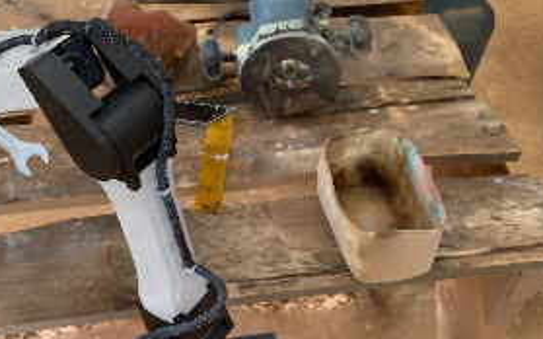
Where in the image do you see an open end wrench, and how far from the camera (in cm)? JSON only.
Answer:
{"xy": [24, 152], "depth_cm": 112.0}

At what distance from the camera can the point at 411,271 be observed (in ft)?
3.601

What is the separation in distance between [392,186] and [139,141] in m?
0.573

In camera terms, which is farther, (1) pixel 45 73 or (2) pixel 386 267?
(2) pixel 386 267

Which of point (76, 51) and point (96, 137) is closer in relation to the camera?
point (96, 137)

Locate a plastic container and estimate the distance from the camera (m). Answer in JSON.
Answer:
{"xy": [401, 217], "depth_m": 1.166}

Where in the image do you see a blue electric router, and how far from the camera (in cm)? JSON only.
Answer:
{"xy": [283, 37], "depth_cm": 117.7}

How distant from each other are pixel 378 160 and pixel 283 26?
0.833 feet

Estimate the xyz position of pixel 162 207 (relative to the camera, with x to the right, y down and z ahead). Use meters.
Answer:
(-0.103, 0.036, 0.767)

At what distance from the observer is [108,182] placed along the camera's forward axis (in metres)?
0.736

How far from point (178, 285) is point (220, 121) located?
462 mm

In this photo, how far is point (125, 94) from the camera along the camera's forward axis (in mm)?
710

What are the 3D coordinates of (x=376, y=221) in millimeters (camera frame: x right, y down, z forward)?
(145, 70, 1157)

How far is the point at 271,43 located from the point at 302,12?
0.403 feet

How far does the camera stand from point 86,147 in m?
0.694

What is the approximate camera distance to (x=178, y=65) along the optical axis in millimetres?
1296

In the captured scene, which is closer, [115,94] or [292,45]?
[115,94]

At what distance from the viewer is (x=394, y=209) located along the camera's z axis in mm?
1173

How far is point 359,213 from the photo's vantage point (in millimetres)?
1162

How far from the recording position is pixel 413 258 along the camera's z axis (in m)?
1.077
